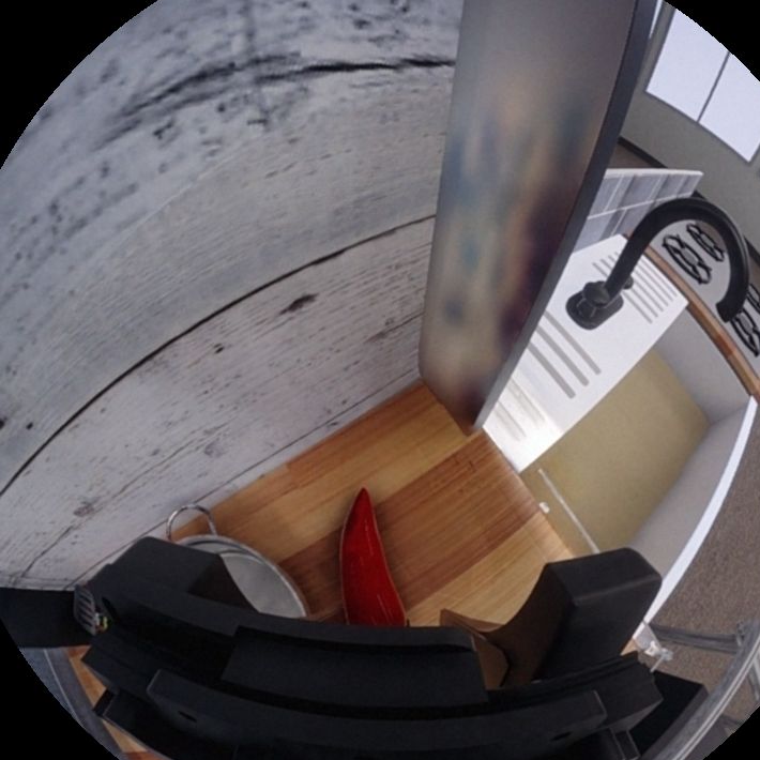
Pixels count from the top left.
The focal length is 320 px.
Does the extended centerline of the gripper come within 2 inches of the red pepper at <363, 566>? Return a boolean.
True
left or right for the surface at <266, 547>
Should be left.
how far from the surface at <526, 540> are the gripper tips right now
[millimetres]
About 87 millimetres straight-line.
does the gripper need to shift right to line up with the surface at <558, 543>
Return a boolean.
True
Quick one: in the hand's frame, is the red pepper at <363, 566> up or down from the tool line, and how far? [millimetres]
It's 23 millimetres up in the gripper's frame.
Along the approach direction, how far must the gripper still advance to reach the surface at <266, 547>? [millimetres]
Still 32 millimetres.
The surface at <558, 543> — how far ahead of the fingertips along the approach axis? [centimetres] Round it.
I'd say 4 centimetres.
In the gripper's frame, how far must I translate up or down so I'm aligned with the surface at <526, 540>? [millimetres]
It's 13 millimetres up.
